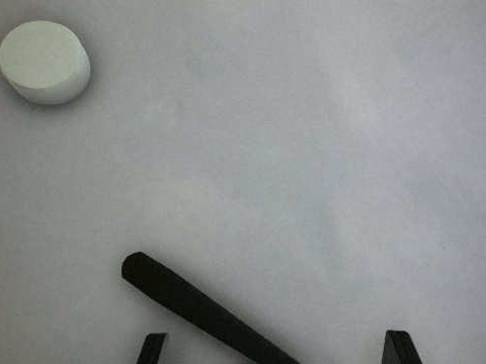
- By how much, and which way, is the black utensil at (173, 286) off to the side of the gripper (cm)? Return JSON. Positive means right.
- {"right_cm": -3.6}
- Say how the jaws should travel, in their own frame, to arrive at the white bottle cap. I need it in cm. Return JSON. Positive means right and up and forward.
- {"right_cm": -8.9, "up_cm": 8.0, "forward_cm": 4.9}
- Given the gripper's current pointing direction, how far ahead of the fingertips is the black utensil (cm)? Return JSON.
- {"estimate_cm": 1.5}
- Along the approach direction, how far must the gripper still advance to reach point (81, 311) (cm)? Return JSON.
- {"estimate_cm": 1.1}
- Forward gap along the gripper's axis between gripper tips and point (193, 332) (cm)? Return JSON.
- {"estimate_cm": 1.1}
